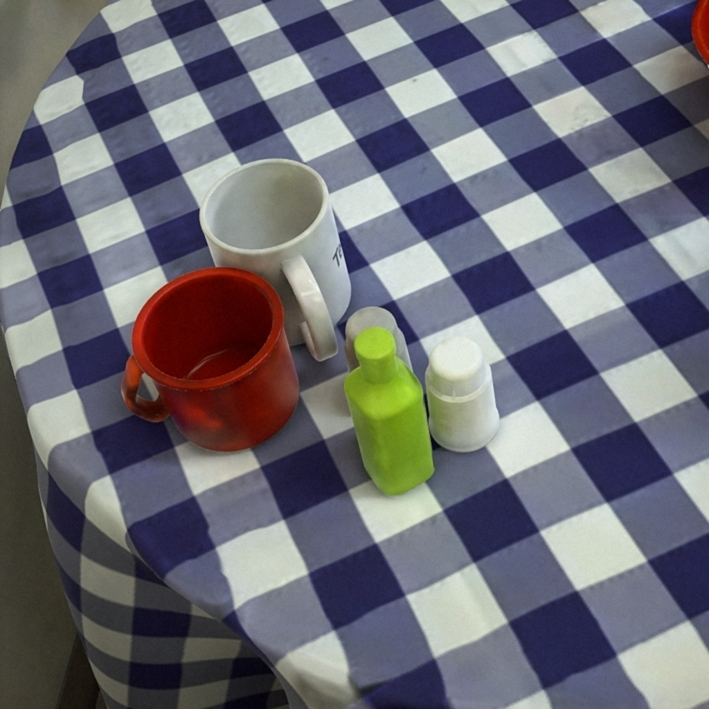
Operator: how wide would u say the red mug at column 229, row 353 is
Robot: ~4 in
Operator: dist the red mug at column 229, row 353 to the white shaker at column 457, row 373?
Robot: ~7 in
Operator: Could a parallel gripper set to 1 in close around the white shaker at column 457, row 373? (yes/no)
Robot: No
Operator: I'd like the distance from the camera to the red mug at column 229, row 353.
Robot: ~30 in
